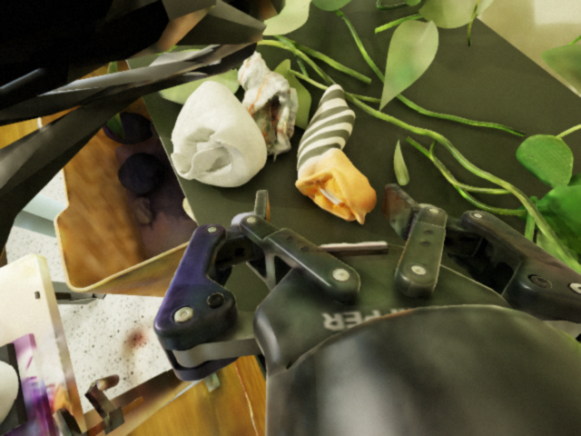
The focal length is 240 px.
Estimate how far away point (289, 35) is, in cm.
27.6
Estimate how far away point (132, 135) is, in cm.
39.7
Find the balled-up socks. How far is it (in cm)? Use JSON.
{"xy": [224, 152], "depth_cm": 17.6}
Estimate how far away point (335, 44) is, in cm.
27.0
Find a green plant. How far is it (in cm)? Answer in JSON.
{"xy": [564, 208], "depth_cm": 16.1}
